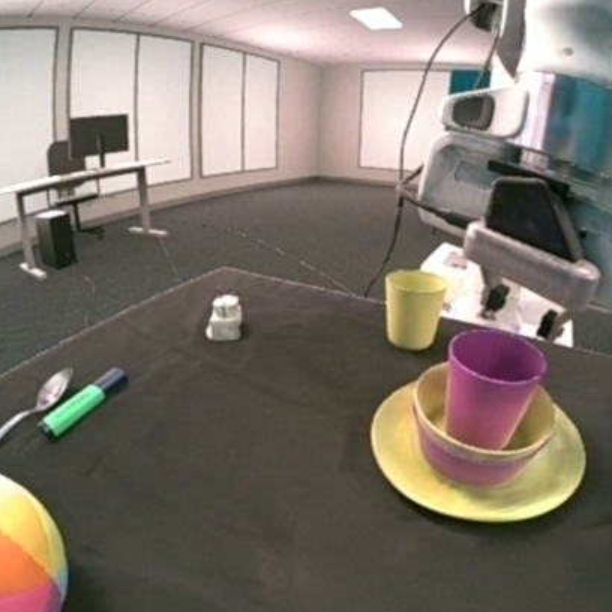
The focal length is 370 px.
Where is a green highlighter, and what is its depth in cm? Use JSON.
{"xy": [69, 413], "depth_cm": 28.9}
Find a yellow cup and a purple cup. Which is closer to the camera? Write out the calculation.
Yellow cup: pixel (420, 312), depth ≈ 42.4 cm
Purple cup: pixel (504, 375), depth ≈ 29.8 cm
Compare the depths: 29.8 < 42.4
Closer: purple cup
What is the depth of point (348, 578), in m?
0.195
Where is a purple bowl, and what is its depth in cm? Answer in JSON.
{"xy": [489, 476], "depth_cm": 24.1}
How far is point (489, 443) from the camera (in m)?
0.261
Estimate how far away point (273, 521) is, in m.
0.234
